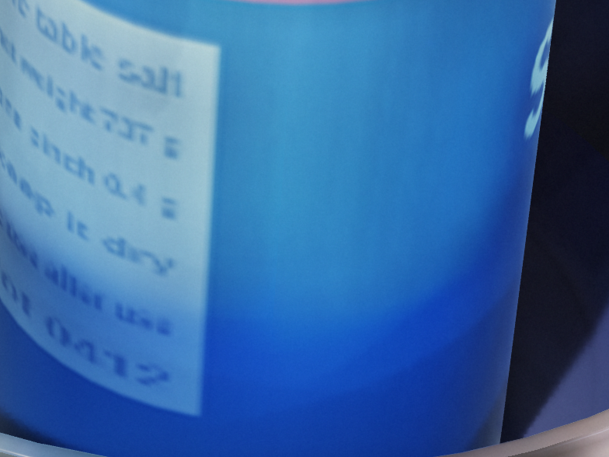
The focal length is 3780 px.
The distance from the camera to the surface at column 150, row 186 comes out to 45.5 cm.
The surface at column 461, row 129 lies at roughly 45.7 cm from the camera.
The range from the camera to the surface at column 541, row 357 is 53.7 cm.
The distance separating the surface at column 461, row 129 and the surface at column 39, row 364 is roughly 6.8 cm.
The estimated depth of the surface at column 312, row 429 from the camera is 47.9 cm.
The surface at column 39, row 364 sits 48.7 cm from the camera.
